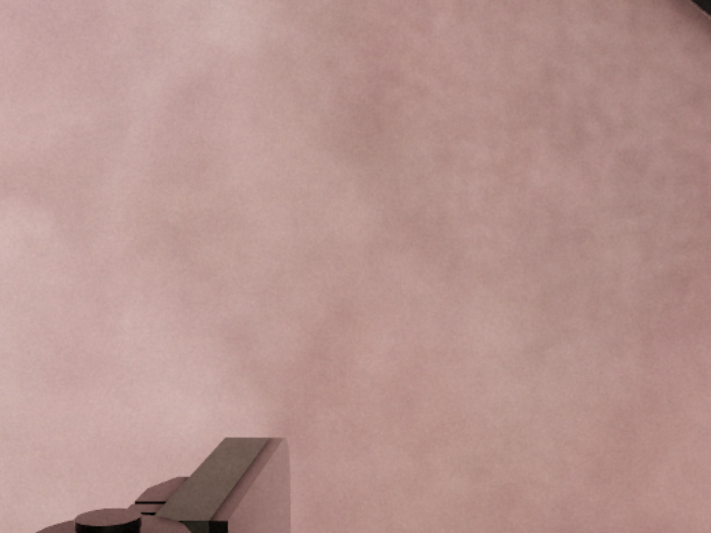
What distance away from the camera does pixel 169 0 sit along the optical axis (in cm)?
19.3

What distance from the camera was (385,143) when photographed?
192 mm

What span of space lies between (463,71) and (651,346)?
0.182 feet

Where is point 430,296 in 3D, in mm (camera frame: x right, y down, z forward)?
(13, 5, 193)

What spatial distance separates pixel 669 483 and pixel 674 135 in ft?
0.192

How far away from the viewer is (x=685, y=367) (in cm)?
19.1

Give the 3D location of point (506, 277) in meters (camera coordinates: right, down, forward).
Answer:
(0.025, 0.002, 0.192)

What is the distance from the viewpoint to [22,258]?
0.644 feet

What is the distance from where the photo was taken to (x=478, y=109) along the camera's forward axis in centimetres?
19.1

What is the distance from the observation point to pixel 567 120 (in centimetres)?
19.0

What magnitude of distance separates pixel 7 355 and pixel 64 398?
1.2cm

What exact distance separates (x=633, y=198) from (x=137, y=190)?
0.269 ft

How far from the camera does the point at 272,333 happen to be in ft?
0.638

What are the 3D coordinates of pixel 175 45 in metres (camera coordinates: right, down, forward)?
(-0.029, -0.036, 0.193)

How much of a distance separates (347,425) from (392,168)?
4.4 cm

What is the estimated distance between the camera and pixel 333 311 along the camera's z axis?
19.4 cm

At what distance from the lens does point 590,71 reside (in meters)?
0.189

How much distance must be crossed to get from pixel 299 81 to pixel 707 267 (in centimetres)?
7.4
